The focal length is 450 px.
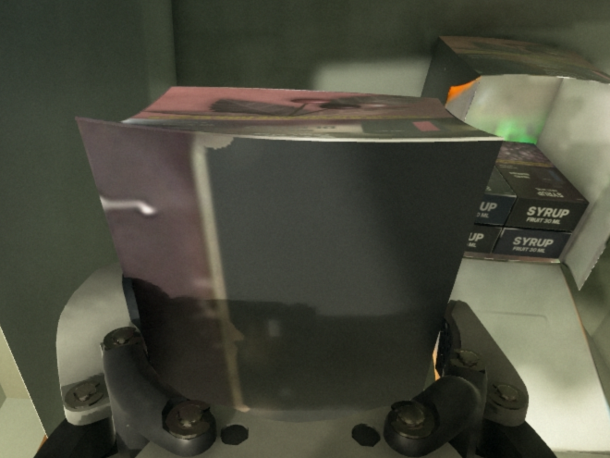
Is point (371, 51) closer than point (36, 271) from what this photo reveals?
No

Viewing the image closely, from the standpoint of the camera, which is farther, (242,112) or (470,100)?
(470,100)

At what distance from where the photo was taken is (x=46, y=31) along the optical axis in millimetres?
177

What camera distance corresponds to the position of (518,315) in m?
0.324

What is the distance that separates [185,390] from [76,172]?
0.121 m

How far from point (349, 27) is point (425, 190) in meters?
0.269

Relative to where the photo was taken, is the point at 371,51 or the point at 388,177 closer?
the point at 388,177

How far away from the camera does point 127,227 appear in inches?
4.59

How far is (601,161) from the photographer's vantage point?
316 millimetres

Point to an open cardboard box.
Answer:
(576,139)

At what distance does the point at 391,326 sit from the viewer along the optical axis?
0.149 m

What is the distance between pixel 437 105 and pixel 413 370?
95 mm

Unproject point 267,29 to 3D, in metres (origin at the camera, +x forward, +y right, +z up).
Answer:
(0.344, -0.029, 0.154)

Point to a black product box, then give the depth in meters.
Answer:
(545, 190), 0.330 meters

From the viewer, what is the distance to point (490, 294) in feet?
1.091

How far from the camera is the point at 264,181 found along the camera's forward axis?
0.113 m

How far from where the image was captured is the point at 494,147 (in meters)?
0.111

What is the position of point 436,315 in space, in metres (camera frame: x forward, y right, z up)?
(0.147, 0.042, -0.027)

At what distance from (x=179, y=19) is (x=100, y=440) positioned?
31.4cm
